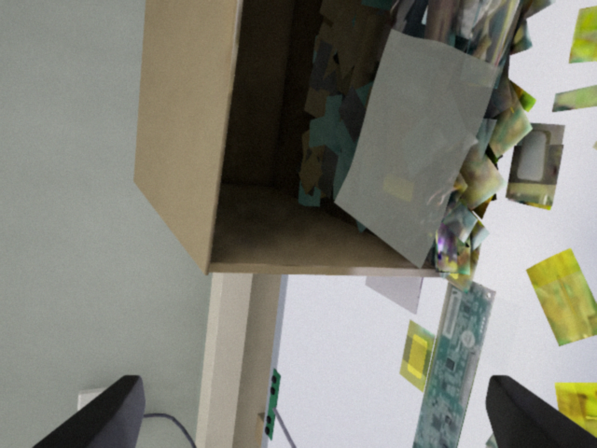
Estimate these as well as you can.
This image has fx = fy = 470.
pre-approach fingertip alignment for the grey-olive flat rectangle at [534, 189] - Right 119 millimeters; up 9 millimeters
required lateral move for the green circuit board at [457, 349] - Right
range to the yellow-green flat rectangle at [562, 292] from gripper tips - 168 millimeters
jaw alignment to the spot at pixel [238, 63] - Left 68 millimeters; up 56 millimeters
